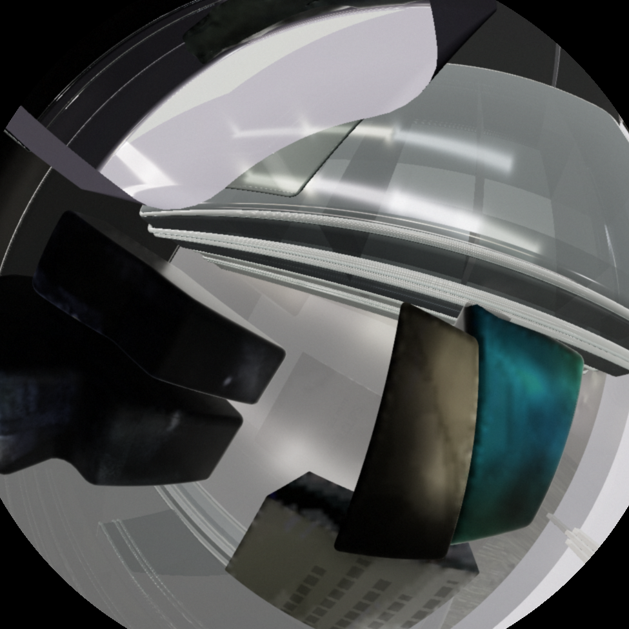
Prompt: Is the black angular block at x=173, y=323 more distant from the camera than 150 millimetres?
Response: No

Prompt: Is the point at x=209, y=379 more distant from the camera than 200 millimetres?
Response: No

Prompt: Is the point at x=156, y=428 more distant from the camera than 200 millimetres?
Response: No

